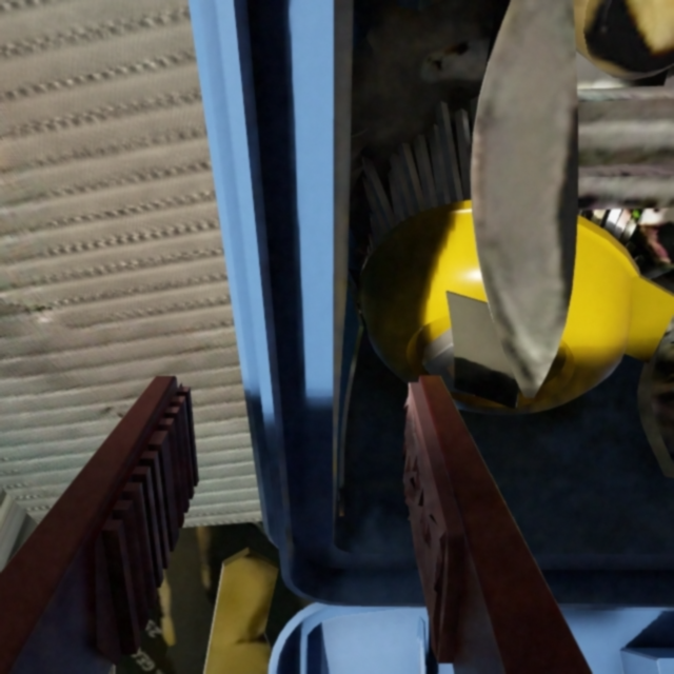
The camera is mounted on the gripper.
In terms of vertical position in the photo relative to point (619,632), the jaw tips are further up.
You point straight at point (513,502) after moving 0.05 m to the right and 0.04 m down.
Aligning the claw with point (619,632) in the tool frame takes 0.10 m to the right and 0.10 m down.
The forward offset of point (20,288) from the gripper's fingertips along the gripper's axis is 0.13 m.
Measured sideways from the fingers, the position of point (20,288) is 0.12 m to the left.
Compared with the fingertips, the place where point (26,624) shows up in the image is lower.
